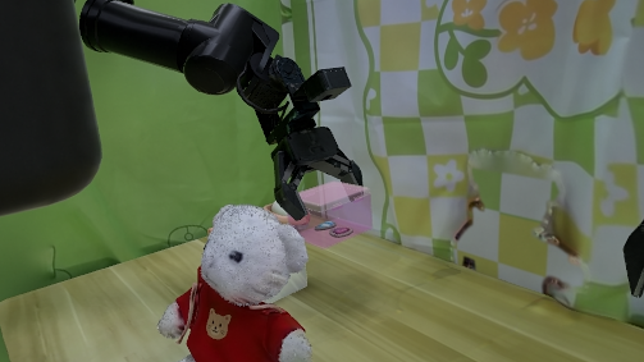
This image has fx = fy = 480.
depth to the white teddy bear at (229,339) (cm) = 48.7
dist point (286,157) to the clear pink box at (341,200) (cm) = 10.1
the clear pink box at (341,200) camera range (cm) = 65.0
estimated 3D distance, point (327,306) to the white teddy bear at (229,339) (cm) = 22.4
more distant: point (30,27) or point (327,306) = point (327,306)
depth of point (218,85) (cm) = 67.9
